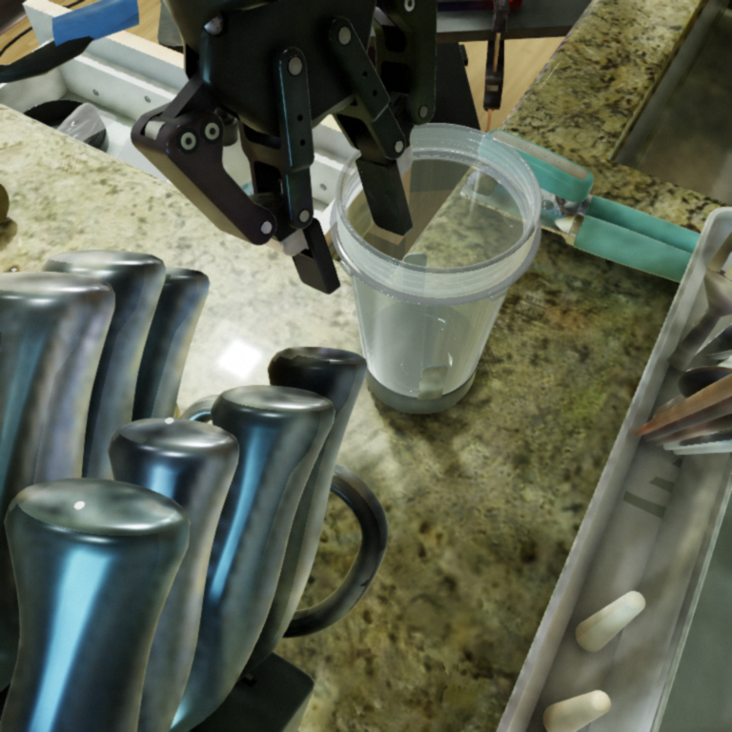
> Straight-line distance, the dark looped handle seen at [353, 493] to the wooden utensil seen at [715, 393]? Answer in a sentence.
The straight-line distance between the dark looped handle seen at [353, 493] and the wooden utensil seen at [715, 393] is 4.8 inches.
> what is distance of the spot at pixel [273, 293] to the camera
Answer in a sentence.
From the look of it, the spot at pixel [273, 293] is 20.1 inches from the camera.
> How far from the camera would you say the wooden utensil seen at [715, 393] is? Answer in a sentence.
Measured from the camera, the wooden utensil seen at [715, 393] is 9.1 inches away.
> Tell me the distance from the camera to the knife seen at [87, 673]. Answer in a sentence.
The knife seen at [87, 673] has a depth from the camera of 4.2 inches.
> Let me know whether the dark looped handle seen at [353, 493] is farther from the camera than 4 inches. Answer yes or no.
Yes
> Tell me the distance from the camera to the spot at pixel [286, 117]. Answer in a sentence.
The distance between the lens and the spot at pixel [286, 117] is 10.3 inches.
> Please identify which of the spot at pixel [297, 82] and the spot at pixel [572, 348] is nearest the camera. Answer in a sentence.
Measured from the camera, the closer of the spot at pixel [297, 82] and the spot at pixel [572, 348] is the spot at pixel [297, 82].
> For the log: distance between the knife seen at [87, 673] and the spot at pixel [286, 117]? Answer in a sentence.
As the crow flies, the knife seen at [87, 673] to the spot at pixel [286, 117] is 8.2 inches.
